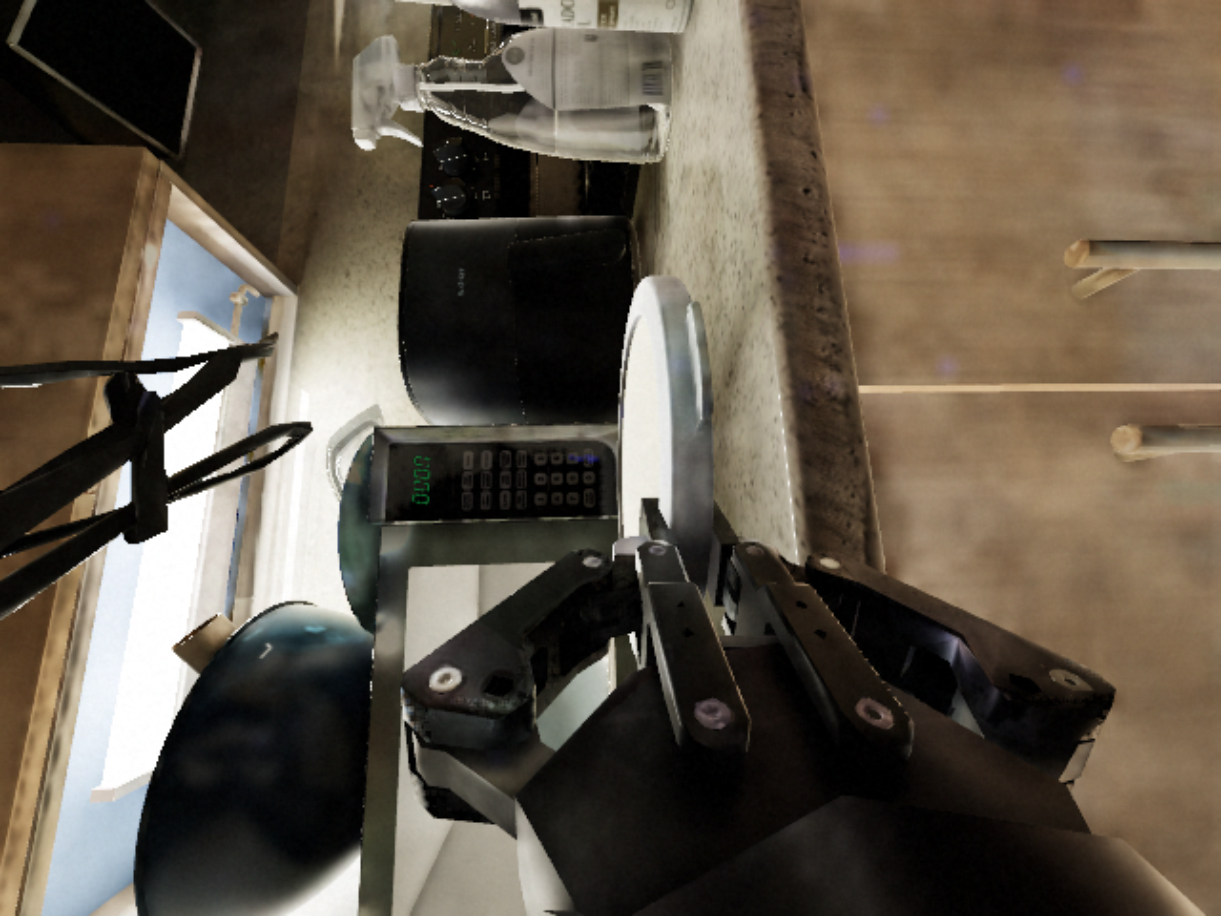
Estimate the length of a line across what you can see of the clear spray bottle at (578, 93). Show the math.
Real size ≈ 21.8 cm
Opposite edges: (415, 86), (673, 98)
Size in pixels = √((673 − 415)² + (98 − 86)²) = 258 px
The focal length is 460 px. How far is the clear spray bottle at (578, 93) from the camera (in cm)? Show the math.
Distance from the camera = focal length × real size / size in pixels = 460 × 21.8 / 258 = 38.9 cm
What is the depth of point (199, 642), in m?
0.41
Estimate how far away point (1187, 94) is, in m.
0.28
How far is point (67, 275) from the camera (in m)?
0.50
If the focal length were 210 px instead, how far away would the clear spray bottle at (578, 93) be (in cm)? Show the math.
Distance from the camera = focal length × real size / size in pixels = 210 × 21.8 / 258 = 17.7 cm
